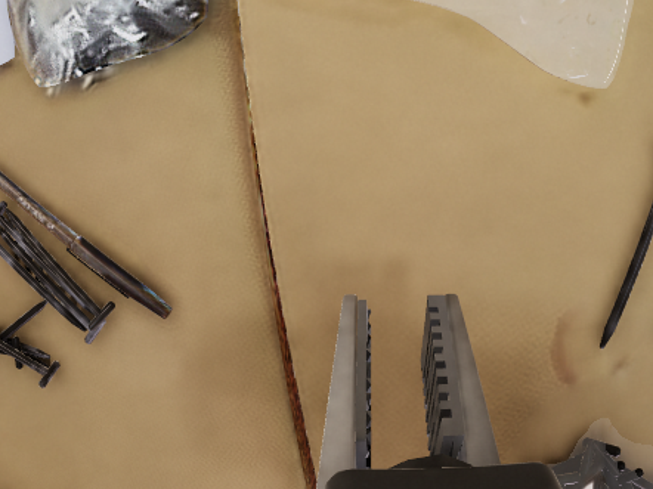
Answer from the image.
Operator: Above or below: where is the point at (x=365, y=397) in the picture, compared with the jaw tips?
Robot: The point at (x=365, y=397) appears below the jaw tips in the picture.
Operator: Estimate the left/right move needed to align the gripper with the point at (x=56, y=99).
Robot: From here, 17.6 cm to the left.
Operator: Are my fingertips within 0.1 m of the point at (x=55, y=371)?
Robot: no
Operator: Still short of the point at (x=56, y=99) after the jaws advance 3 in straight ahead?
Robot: yes
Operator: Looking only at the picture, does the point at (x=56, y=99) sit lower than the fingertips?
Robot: No.
